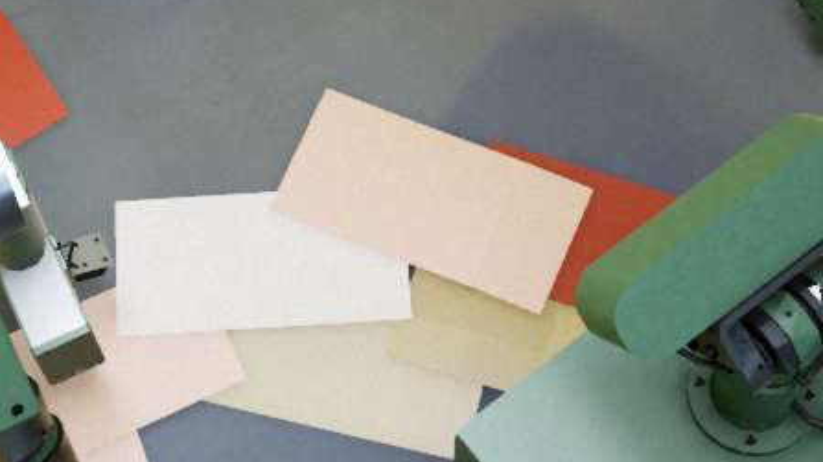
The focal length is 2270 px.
length estimate for the peach envelope near [417, 192] (meters): 0.22
the peach envelope near [417, 192] range from camera (meters): 1.71
the white envelope near [262, 254] real-world length (meters): 0.20
the beige envelope near [326, 370] z distance from camera (meters): 1.67
